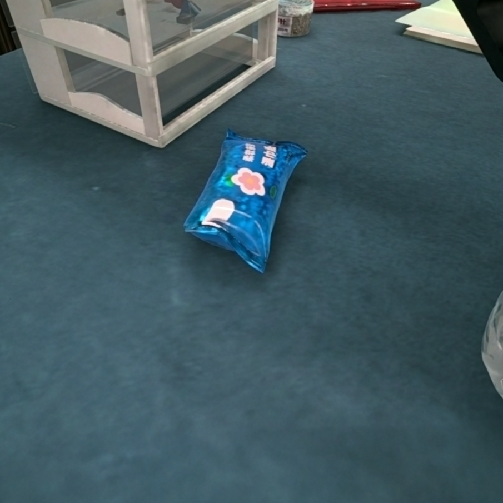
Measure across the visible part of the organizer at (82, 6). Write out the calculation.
Real size ≈ 25.9 cm
Edges: (16, 47), (276, 47)
Size in pixels = 276 - 16 = 260 px
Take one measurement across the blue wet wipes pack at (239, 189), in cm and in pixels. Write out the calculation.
Real size ≈ 5.0 cm
Edges: (210, 176), (278, 207)
Size in pixels = √((278 - 210)² + (207 - 176)²) = 75 px
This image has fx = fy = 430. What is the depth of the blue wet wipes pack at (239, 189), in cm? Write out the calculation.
Depth = focal length × real size / size in pixels = 430 × 5.0 / 75 = 28.7 cm
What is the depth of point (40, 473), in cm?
17.4
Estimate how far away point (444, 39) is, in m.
0.575
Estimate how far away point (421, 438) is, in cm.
19.1
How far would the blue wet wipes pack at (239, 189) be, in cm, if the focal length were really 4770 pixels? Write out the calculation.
Depth = focal length × real size / size in pixels = 4770 × 5.0 / 75 = 318.0 cm
